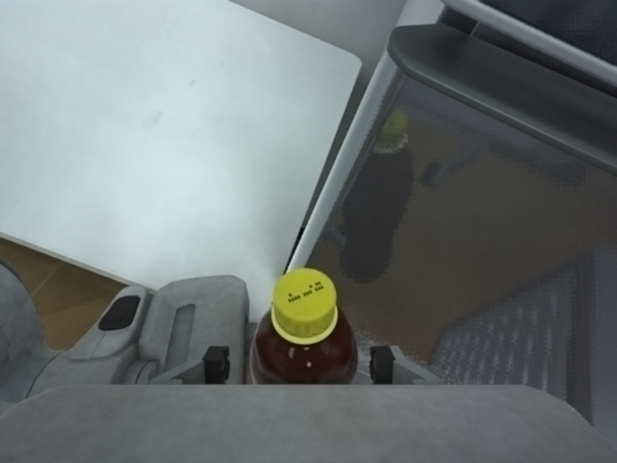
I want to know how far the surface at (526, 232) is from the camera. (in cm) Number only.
17.7
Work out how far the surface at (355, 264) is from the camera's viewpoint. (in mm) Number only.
258
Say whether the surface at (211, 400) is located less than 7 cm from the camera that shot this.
No.
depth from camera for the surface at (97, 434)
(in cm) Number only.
10.5
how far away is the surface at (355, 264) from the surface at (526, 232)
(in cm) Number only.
11.6
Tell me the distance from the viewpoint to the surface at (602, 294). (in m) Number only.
0.192
